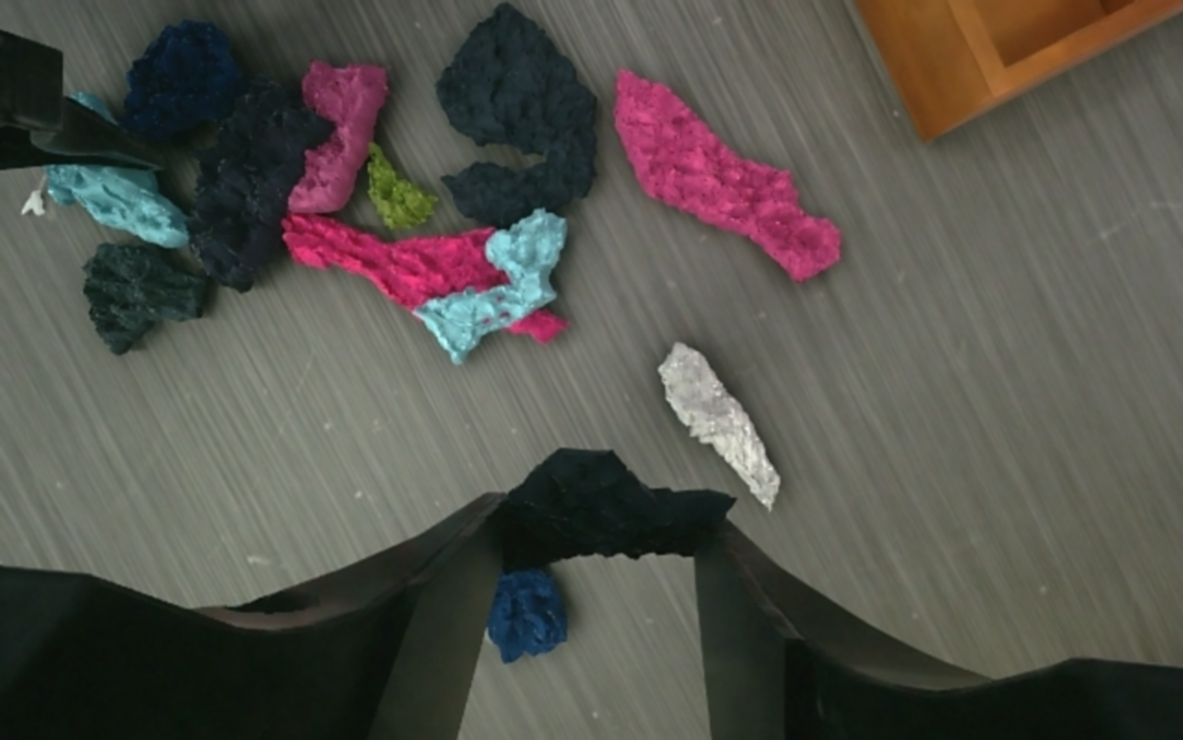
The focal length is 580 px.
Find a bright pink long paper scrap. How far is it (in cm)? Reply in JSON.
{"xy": [657, 152], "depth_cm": 24.6}
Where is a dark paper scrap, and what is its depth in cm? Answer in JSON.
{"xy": [503, 86], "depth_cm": 24.8}
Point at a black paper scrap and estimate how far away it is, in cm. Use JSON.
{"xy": [577, 483], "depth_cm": 11.9}
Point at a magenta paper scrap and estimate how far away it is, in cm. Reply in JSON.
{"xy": [457, 269], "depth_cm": 24.6}
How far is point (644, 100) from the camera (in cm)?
24.6
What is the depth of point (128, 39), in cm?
26.0
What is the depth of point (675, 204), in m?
0.252
